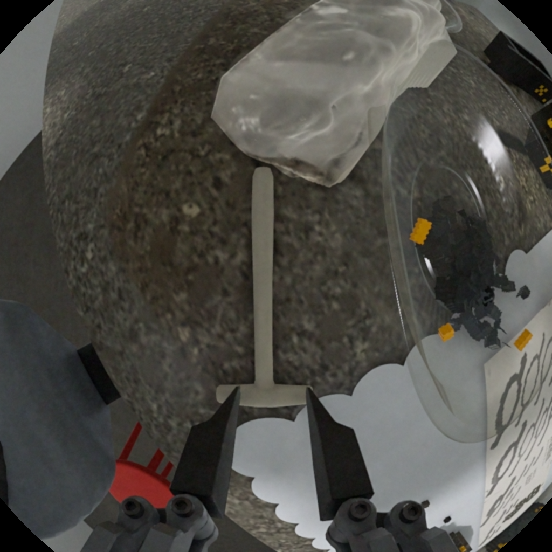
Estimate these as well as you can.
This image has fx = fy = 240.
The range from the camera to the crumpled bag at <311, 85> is 7.2 centimeters.
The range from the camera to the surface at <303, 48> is 7.0 centimeters.
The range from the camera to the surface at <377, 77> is 6.7 centimeters.
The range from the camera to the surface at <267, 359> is 12.5 centimeters.
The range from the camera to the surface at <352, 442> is 6.2 centimeters.
